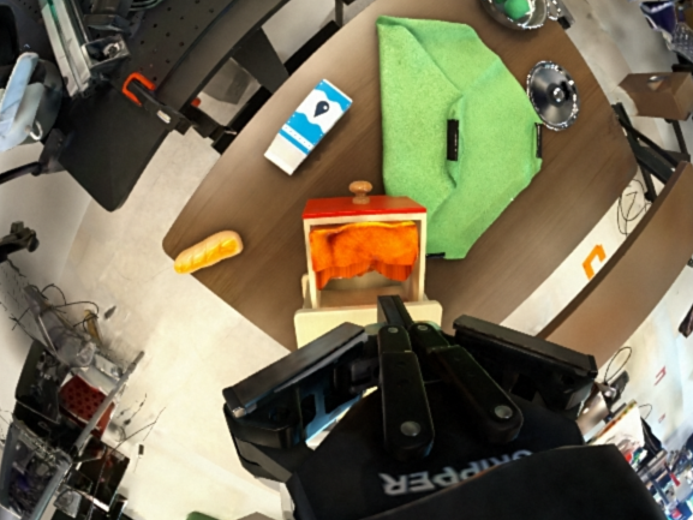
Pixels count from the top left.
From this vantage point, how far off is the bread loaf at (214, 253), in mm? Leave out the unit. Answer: 365
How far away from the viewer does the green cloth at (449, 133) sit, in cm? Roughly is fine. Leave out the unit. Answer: 35
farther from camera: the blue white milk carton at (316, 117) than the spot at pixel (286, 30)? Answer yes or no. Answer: No
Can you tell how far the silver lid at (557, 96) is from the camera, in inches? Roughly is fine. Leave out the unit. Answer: 13
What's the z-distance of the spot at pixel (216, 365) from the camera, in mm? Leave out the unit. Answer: 1285
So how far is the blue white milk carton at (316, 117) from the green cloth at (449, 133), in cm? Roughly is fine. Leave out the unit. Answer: 16
